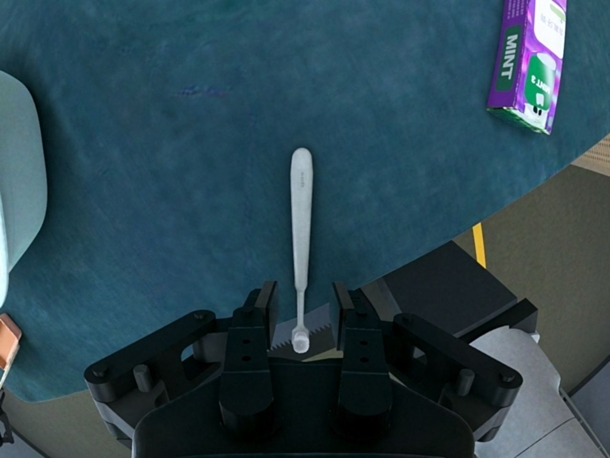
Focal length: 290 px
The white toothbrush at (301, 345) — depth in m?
Approx. 0.256 m.
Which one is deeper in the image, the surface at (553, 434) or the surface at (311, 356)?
The surface at (311, 356).
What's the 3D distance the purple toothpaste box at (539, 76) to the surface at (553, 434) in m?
Approx. 0.311 m.
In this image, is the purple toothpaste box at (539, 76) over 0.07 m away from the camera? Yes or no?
Yes.
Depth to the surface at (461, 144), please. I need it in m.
Approx. 0.208 m.
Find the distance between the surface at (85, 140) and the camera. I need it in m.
Approx. 0.186 m.
